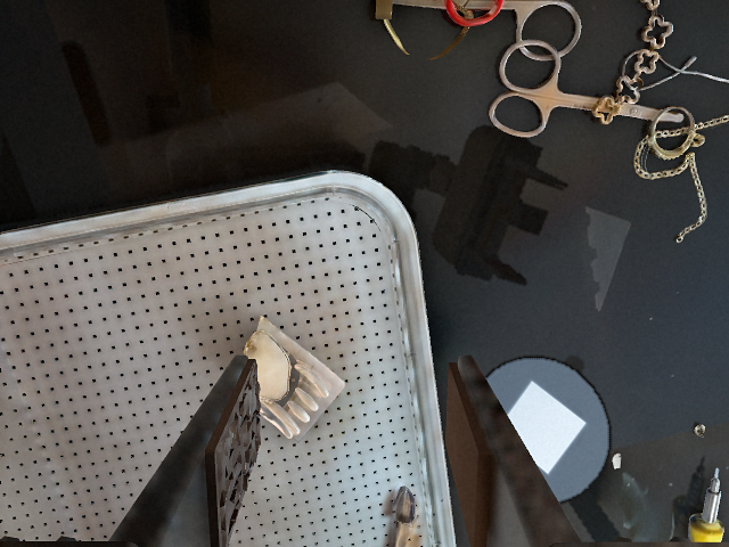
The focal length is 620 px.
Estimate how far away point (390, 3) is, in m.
0.245
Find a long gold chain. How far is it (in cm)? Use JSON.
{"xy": [666, 133], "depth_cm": 28.6}
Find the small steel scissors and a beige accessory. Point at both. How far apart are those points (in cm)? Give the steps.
Small steel scissors: at (547, 99), depth: about 27.6 cm
Beige accessory: at (271, 364), depth: about 28.2 cm
Offset across the image: about 17.0 cm
Depth offset = 28.2 - 27.6 = 0.6 cm
Distance = sqrt(offset across the image^2 + depth offset^2) = sqrt(17.0^2 + 0.6^2) = 17.0 cm
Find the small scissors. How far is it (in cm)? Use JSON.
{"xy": [522, 6], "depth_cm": 26.2}
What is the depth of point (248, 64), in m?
0.255
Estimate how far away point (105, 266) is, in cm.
26.9
